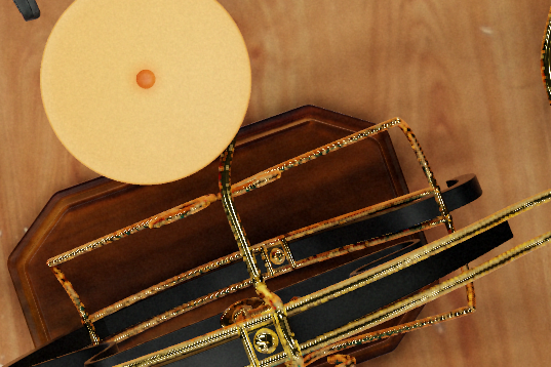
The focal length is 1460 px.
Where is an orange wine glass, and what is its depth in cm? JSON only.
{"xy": [156, 111], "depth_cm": 52.6}
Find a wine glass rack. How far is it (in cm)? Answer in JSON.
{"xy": [240, 262], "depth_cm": 76.3}
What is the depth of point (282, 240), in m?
0.754
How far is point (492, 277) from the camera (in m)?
0.804
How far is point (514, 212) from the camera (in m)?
0.531
